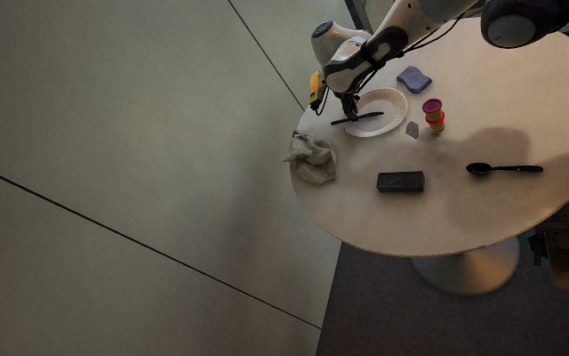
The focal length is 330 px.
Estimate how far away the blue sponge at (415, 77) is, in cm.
114.0
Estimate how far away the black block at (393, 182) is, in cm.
90.6
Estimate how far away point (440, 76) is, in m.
1.082
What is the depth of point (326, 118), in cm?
125.9
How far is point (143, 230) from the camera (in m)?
1.017
